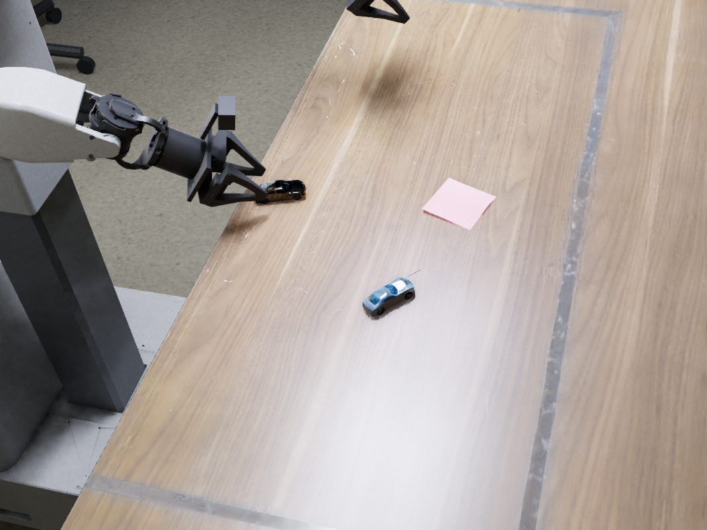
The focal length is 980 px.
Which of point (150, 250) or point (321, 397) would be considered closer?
point (321, 397)

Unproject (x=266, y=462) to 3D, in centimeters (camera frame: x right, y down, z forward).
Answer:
(-9.7, 22.1, 109.0)

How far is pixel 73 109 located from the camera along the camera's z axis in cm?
123.4

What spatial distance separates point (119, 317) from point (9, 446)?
1.023 ft

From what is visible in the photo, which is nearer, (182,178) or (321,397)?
(321,397)

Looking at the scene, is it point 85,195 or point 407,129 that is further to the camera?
point 85,195

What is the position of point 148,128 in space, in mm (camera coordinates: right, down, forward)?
(-623, -415, 2966)

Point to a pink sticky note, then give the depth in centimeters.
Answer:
(465,197), 135.9 centimeters

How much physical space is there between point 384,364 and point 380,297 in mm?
91

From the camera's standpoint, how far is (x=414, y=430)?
1.10 meters

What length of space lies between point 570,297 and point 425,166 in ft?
1.03

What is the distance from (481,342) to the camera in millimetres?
1182

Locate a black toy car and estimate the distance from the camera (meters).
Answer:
[277, 188], 1.375 meters

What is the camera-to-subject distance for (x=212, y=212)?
267.9 centimetres

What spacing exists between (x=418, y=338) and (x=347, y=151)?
1.233 ft

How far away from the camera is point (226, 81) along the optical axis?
3.10 meters

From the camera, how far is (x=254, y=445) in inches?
43.58

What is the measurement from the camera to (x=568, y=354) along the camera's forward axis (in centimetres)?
115.9

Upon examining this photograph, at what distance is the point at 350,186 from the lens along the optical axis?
4.585ft
